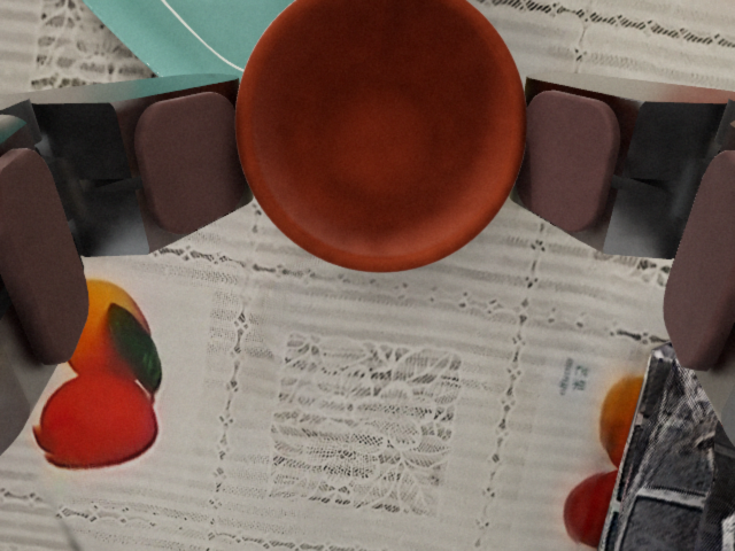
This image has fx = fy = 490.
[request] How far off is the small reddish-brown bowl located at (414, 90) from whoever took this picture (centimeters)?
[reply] about 15 cm
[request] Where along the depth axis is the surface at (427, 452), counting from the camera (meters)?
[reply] about 0.22 m
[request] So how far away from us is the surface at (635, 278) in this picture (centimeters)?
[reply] about 21 cm
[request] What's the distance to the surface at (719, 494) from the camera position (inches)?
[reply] about 7 in
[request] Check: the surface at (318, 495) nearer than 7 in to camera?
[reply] no
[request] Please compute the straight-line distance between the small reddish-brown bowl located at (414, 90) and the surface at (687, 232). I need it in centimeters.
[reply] about 9 cm
